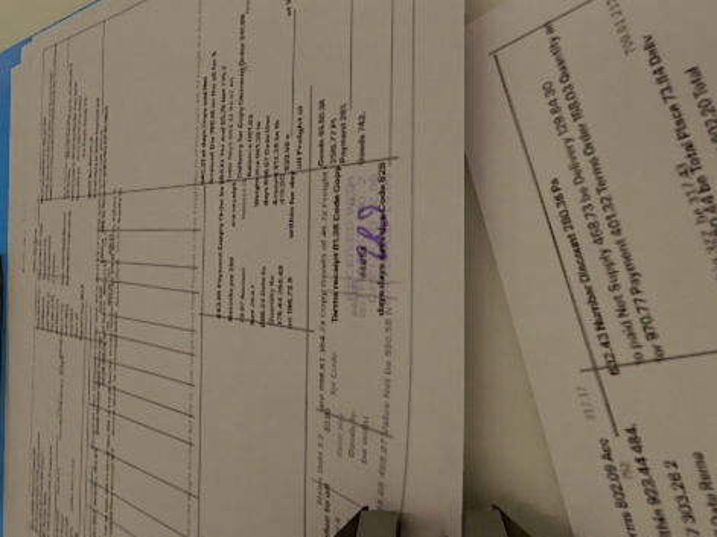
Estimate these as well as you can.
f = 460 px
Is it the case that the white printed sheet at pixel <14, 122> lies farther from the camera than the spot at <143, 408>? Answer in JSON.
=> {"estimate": true}
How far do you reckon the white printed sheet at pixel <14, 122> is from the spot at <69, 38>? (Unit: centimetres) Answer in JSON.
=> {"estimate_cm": 6.3}
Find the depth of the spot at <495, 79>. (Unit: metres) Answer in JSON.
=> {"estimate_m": 0.086}
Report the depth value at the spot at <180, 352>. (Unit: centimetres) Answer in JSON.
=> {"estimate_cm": 14.5}
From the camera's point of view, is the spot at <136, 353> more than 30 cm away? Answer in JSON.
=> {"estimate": false}
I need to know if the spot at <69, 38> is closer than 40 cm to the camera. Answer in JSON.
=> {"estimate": true}
